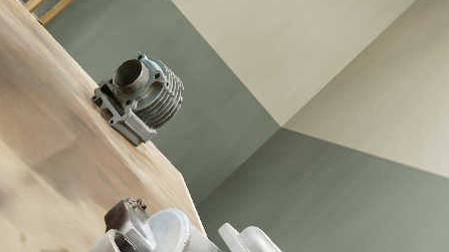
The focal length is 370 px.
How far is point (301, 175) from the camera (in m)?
1.756
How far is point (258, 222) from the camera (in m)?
1.694
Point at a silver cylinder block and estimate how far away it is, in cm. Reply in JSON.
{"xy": [137, 86], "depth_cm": 58.0}
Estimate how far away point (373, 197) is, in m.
1.277
